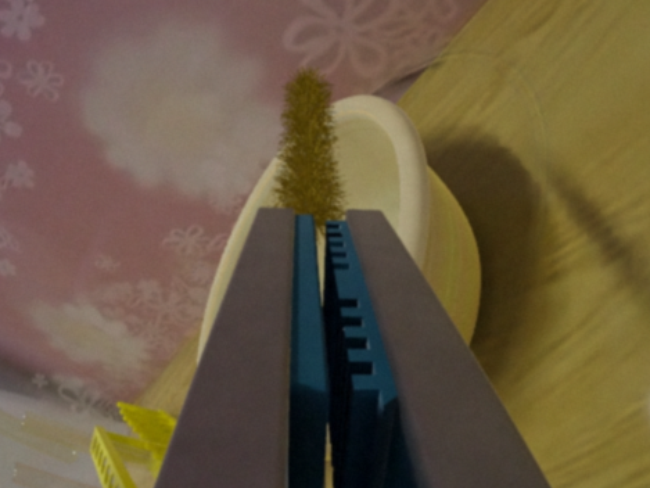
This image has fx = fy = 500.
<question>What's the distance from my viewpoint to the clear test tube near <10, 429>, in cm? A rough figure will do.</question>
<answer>32</answer>
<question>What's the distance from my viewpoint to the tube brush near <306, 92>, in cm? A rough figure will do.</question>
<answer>17</answer>
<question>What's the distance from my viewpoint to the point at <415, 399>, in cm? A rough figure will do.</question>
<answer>3</answer>
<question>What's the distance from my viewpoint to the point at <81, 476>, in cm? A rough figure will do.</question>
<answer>67</answer>
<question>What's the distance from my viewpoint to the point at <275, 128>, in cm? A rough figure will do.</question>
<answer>43</answer>
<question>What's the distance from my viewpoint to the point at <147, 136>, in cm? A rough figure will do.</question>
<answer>43</answer>
